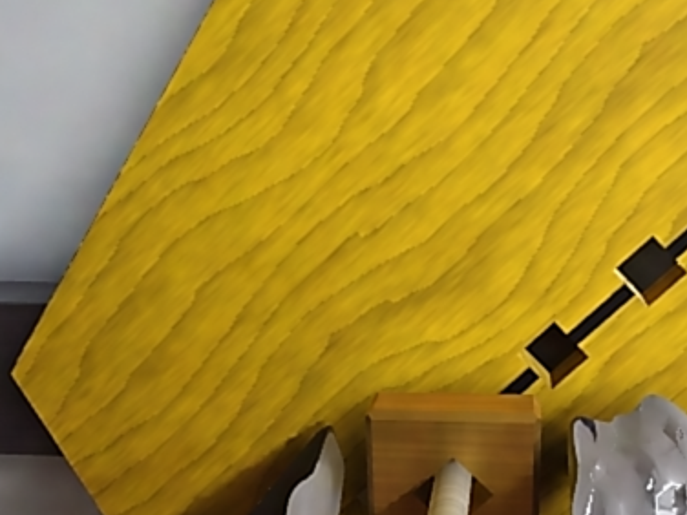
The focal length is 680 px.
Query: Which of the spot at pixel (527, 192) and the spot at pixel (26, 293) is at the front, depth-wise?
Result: Should be the spot at pixel (527, 192).
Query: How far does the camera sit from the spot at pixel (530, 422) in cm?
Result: It's 9cm away.
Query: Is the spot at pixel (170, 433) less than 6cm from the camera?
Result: no
